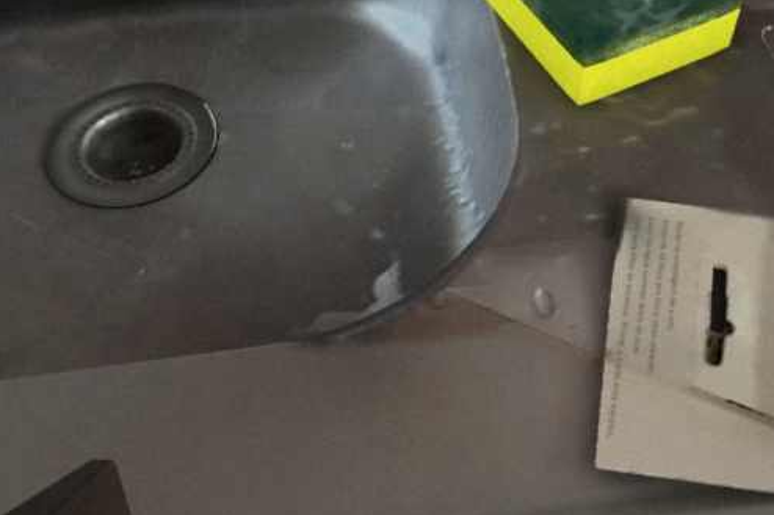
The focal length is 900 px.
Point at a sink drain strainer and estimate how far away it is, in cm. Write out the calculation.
Position in the image: (96, 158)
Edge pixels: (48, 145), (214, 145)
Span in the image = 214 − 48 = 166 px
True span ≈ 9.5 cm
Depth = focal length × true span / span in the image = 900 × 9.5 / 166 = 51.5 cm
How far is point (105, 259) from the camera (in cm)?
46.0
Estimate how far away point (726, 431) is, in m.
0.274
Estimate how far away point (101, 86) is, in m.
0.531
